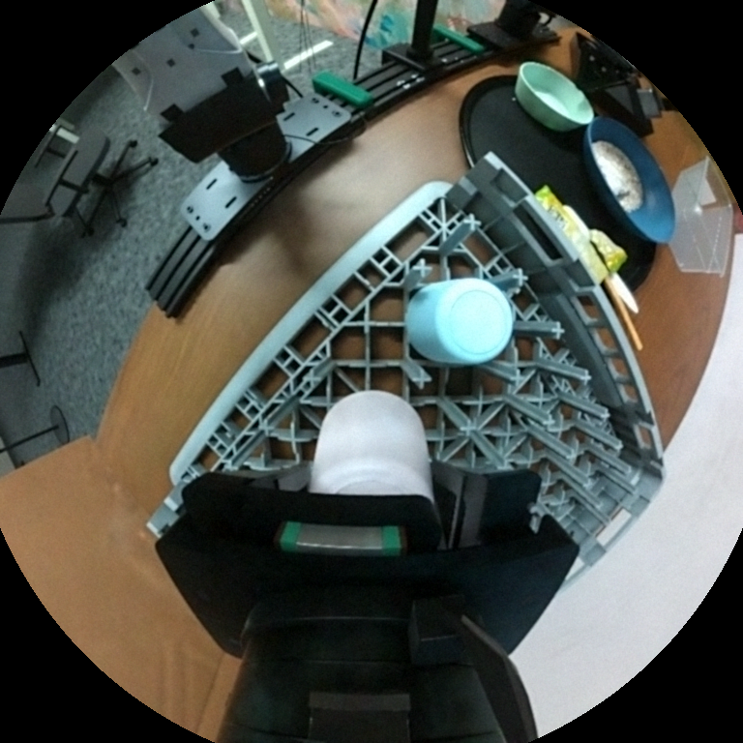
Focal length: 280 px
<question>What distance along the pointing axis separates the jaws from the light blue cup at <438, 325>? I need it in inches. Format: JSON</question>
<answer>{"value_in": 1.5}</answer>
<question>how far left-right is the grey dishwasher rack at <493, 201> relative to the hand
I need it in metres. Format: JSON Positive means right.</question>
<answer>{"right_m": 0.106}</answer>
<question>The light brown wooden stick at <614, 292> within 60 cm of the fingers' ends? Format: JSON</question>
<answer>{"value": true}</answer>
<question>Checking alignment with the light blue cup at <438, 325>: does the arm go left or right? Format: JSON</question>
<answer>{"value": "right"}</answer>
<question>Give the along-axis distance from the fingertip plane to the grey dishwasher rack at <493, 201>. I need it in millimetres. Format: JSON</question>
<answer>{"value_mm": 77}</answer>
